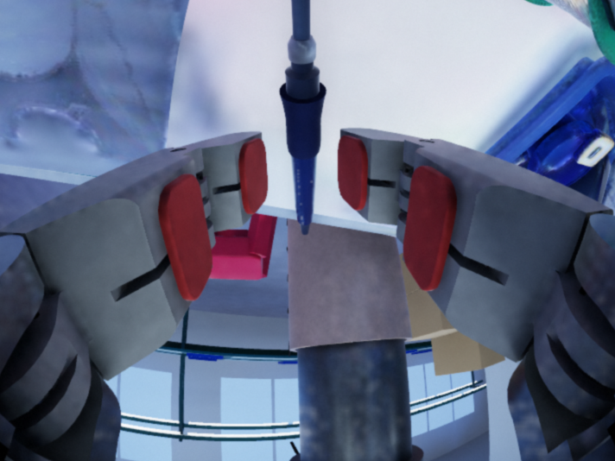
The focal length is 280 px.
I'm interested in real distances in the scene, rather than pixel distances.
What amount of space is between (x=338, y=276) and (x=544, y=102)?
0.253 m

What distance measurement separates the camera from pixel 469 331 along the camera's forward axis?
56mm

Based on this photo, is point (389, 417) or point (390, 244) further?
point (390, 244)

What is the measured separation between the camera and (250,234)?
111.7cm

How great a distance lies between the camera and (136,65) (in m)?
0.108

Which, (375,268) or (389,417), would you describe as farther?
(375,268)

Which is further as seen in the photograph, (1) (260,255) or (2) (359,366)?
(1) (260,255)

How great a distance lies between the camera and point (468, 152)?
0.072 meters

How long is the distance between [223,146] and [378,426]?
11.22 inches

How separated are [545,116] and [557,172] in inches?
2.12

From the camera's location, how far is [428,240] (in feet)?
0.211

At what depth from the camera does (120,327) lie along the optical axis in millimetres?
47

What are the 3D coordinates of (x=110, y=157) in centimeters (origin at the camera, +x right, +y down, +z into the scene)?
(-14.3, -5.3, 16.3)

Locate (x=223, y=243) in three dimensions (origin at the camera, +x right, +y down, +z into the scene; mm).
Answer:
(-336, 51, 1082)

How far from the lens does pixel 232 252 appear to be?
1.068m

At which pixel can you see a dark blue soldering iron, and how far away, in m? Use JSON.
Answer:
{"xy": [305, 89], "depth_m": 0.115}

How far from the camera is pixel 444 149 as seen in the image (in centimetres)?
7.3

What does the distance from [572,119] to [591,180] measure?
64 millimetres
